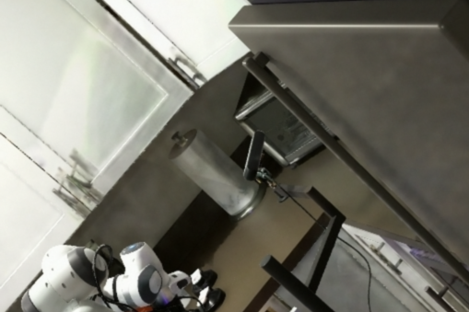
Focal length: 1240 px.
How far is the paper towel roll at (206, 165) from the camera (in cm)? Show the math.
Physical size ~ 28.8 cm
Opposite edges: (184, 144), (248, 204)
Apparent size = sqrt((248 - 184)**2 + (204 - 144)**2) = 88 px
Depth = focal length * physical size / apparent size = 1240 * 28.8 / 88 = 405.8 cm
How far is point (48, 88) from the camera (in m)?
3.557
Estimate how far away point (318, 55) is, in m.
2.161
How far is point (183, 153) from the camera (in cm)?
387.4
